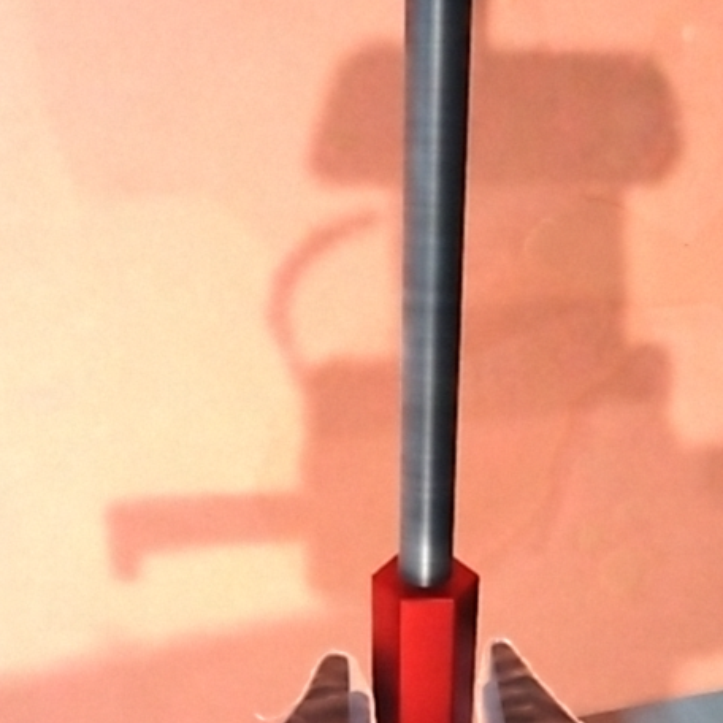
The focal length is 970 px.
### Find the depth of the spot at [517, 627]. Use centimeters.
28 centimeters

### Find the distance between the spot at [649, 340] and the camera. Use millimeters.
260 millimeters

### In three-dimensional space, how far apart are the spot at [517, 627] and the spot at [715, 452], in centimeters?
8 centimeters

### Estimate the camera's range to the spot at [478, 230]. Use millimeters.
239 millimeters

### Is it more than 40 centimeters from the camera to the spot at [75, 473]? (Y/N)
N

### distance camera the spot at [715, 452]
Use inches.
11 inches

